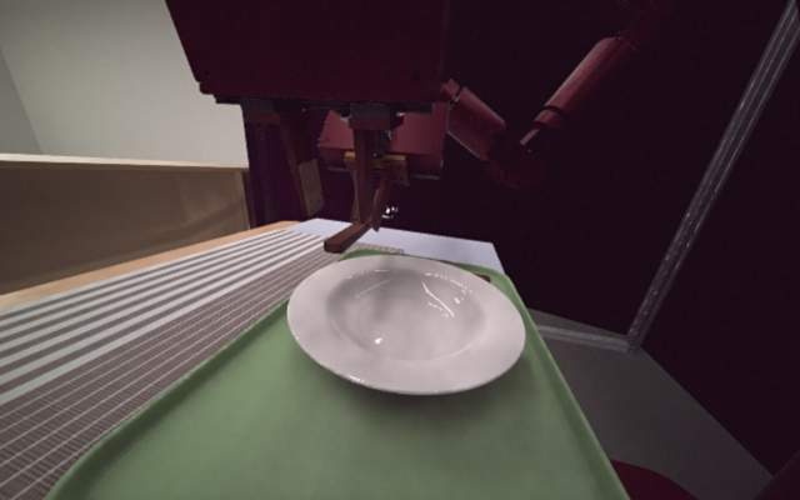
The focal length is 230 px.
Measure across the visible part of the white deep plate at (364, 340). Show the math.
Real size ~ 19.2 cm
Edges: (287, 311), (524, 338)
Size in pixels = sqrt((524 - 287)**2 + (338 - 311)**2) = 239 px
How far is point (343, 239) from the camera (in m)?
0.188
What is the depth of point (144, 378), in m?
0.168
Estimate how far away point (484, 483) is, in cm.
12.5
